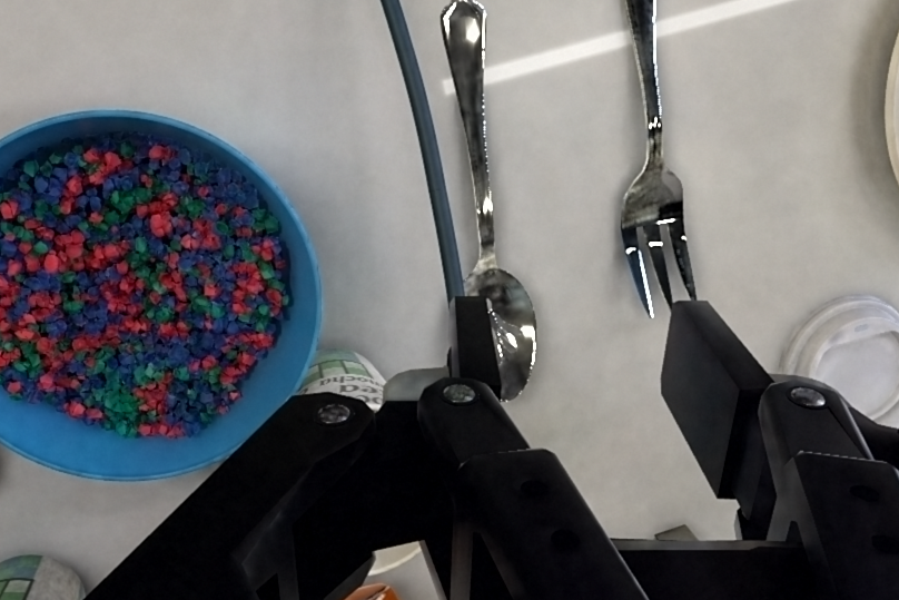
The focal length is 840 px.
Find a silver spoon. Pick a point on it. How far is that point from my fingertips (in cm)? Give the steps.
Where the fingertips would meet: at (569, 339), depth ~ 17.1 cm
Silver spoon: at (519, 306), depth ~ 48.5 cm
Ahead = object depth - fingertip depth = 48.5 - 17.1 = 31.4 cm
Right of the fingertips ~ 2.9 cm
Down from the fingertips ~ -1.2 cm
Straight-line distance = sqrt(ahead**2 + right**2 + down**2) = sqrt(31.4**2 + 2.9**2 + (-1.2)**2) = 31.6 cm
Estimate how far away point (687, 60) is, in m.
0.465
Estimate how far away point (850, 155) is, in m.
0.503
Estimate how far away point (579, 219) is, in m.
0.482
